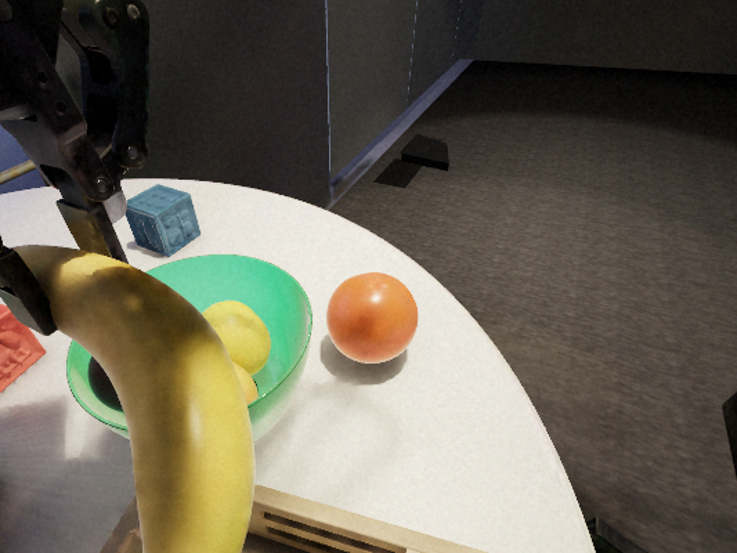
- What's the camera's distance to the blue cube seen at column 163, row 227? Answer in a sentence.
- The depth is 44.0 cm.
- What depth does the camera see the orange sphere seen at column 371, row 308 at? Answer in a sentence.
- I'd say 28.9 cm.
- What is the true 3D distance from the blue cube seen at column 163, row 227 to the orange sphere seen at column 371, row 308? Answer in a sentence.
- They're about 26.8 cm apart.
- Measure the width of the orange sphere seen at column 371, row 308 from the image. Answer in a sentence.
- It measures about 6.7 cm.
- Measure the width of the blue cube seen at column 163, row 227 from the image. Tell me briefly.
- Just about 7.5 cm.
